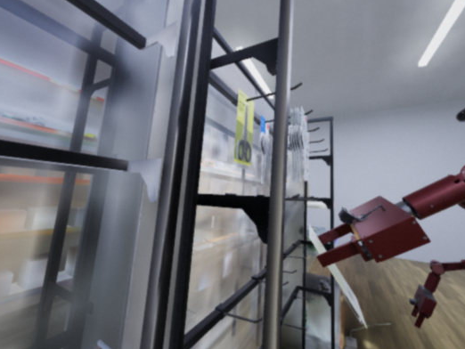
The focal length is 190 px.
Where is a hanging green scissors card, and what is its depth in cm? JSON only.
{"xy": [245, 128], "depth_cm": 50.3}
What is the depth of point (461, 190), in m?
0.31
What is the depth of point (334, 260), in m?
0.35
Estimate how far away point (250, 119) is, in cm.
54.2
